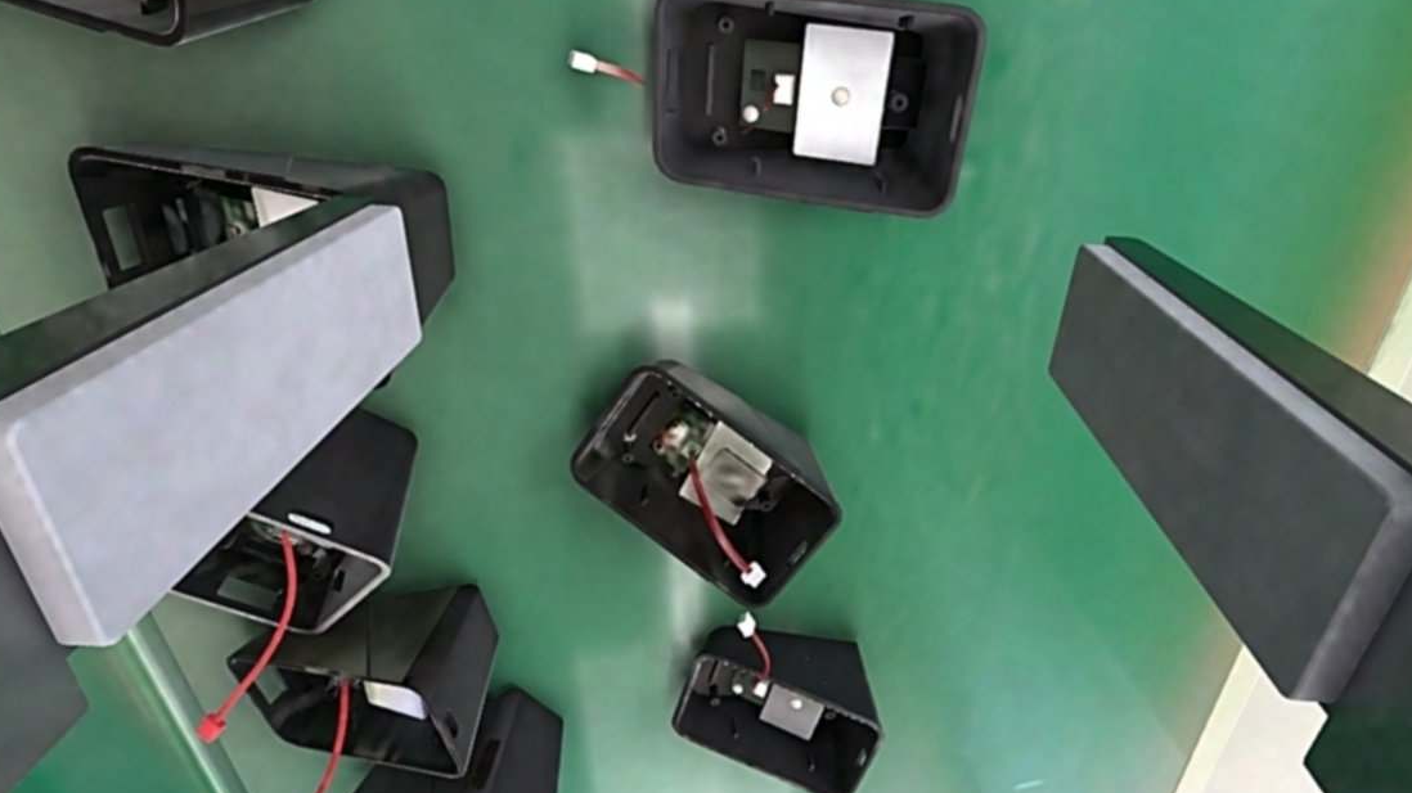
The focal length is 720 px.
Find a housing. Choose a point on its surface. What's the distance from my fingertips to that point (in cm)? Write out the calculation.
Where the fingertips would meet: at (739, 292), depth ≈ 8.8 cm
Housing: at (821, 688), depth ≈ 23.6 cm
Forward = object depth − fingertip depth = 23.6 − 8.8 = 14.8 cm
Right of the fingertips ≈ 2.1 cm
Down from the fingertips ≈ 12.0 cm
Straight-line distance = √(forward² + right² + down²) = √(14.8² + 2.1² + 12.0²) = 19.2 cm
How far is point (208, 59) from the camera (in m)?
0.148
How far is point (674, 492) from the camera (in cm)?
21.0
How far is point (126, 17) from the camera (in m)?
0.116
